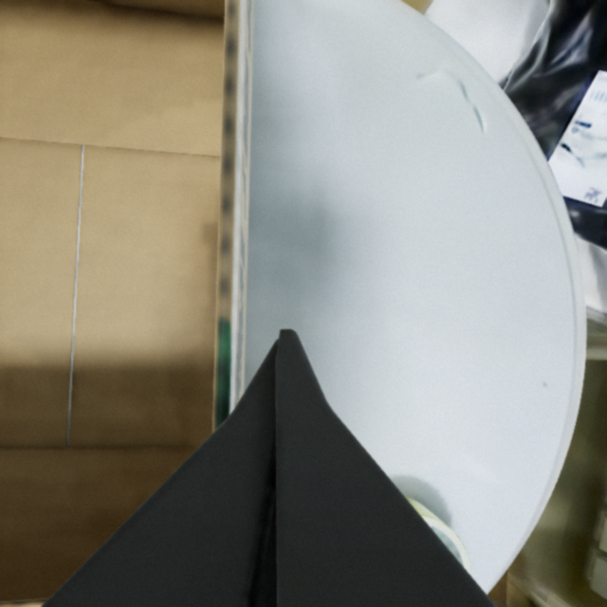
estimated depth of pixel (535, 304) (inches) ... 16.4
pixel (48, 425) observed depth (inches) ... 13.6
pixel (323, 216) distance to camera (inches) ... 15.4
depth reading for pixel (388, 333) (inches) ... 15.5
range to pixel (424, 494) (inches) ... 15.3
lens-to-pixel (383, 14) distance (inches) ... 16.3
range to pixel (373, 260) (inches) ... 15.6
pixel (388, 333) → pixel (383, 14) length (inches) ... 10.4
